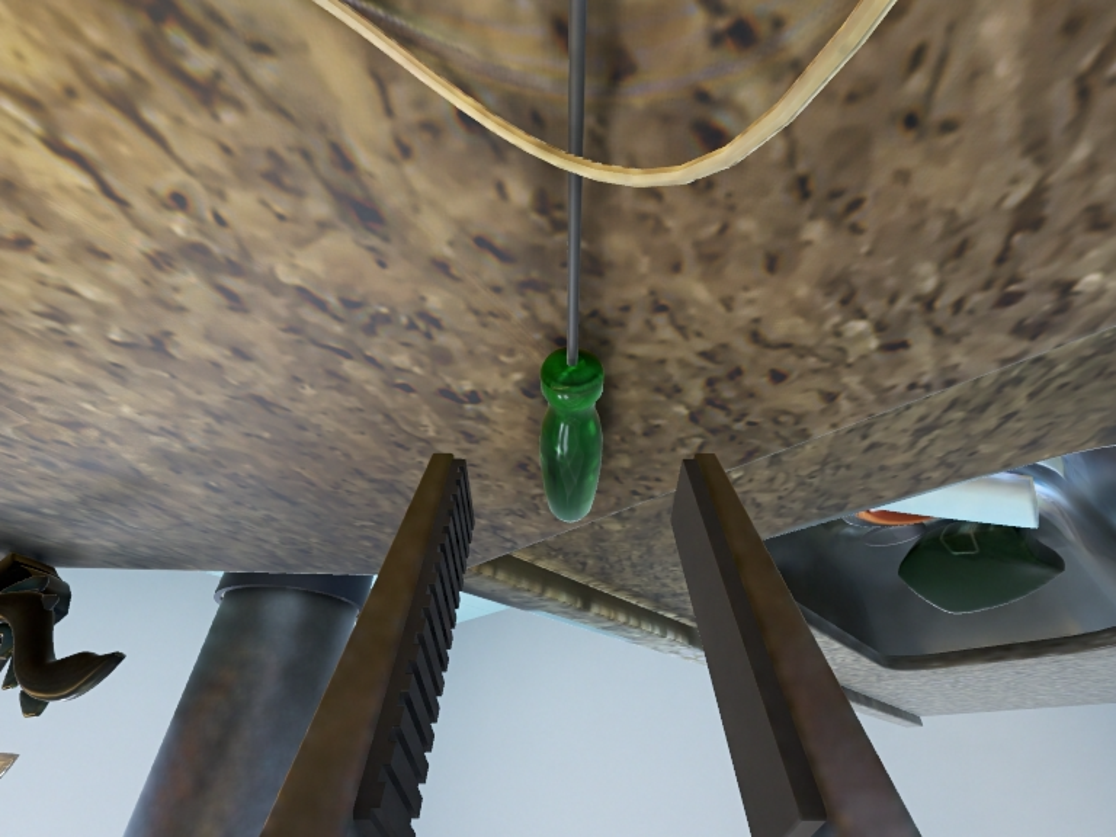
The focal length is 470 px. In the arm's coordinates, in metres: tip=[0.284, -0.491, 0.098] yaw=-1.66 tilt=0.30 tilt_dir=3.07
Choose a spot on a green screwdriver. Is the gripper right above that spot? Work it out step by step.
Green screwdriver: at (567, 461)
Where the gripper would land: (569, 354)
Error right in the image ~ -0.001 m
Error up in the image ~ -0.039 m
Image right, in the arm's axes = (cos(yaw), sin(yaw)) = (cos(-1.66), sin(-1.66)) = (-0.089, -0.996)
Image up, in the arm's axes = (-sin(yaw), cos(yaw)) = (0.996, -0.089)
Move = error right * image right + error up * image up = -0.001 * (-0.089, -0.996) + (-0.039) * (0.996, -0.089) = (-0.039, 0.004) m
Goal = tip + move = (0.284, -0.491) + (-0.039, 0.004) = (0.245, -0.487) m
Length of the move = sqrt((-0.039)**2 + 0.004**2) = 0.039 m
Lined up (within 0.02 m)? 0.039 >= 0.02, so no
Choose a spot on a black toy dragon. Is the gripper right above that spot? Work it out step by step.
Black toy dragon: at (26, 613)
Where the gripper would land: (569, 354)
Error right in the image ~ -0.250 m
Error up in the image ~ -0.132 m
Image right, in the arm's axes = (cos(yaw), sin(yaw)) = (cos(-1.66), sin(-1.66)) = (-0.089, -0.996)
Image up, in the arm's axes = (-sin(yaw), cos(yaw)) = (0.996, -0.089)
Move = error right * image right + error up * image up = -0.250 * (-0.089, -0.996) + (-0.132) * (0.996, -0.089) = (-0.109, 0.261) m
Goal = tip + move = (0.284, -0.491) + (-0.109, 0.261) = (0.175, -0.230) m
Length of the move = sqrt((-0.109)**2 + 0.261**2) = 0.283 m
Lined up (within 0.02 m)? 0.283 >= 0.02, so no
